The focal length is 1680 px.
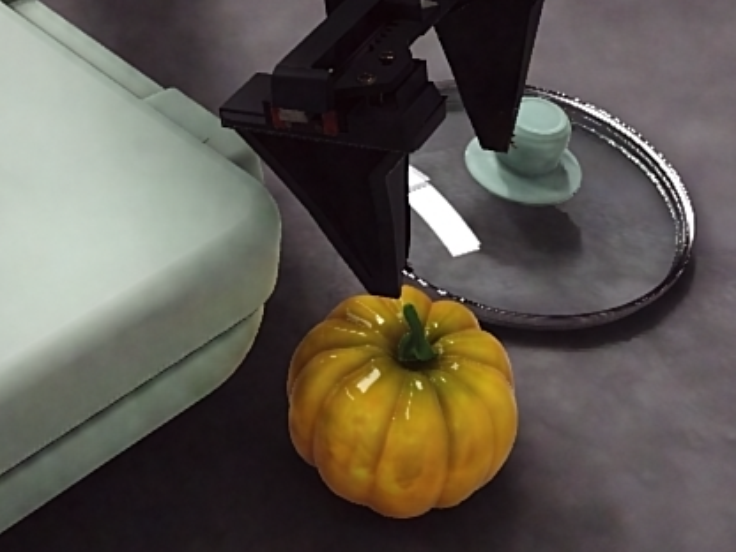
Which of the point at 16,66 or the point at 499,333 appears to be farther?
the point at 499,333

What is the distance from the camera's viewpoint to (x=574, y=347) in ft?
2.207

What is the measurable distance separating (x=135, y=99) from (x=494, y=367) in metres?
0.158

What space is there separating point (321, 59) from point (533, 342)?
0.781ft

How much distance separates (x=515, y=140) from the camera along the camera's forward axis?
690 millimetres

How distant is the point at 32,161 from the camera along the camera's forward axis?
1.861 feet

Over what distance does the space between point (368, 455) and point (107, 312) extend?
0.340 feet

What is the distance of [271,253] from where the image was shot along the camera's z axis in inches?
22.36

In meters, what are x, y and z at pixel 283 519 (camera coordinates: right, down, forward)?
(-0.029, 0.085, 0.586)

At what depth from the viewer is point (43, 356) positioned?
1.653 ft

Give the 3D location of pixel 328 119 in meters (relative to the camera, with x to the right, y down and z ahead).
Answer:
(-0.011, -0.043, 0.464)

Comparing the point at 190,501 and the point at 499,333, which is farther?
the point at 499,333

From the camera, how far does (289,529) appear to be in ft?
1.911

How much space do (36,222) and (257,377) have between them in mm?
123

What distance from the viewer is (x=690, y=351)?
68.2 cm

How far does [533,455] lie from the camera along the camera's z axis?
62.6cm
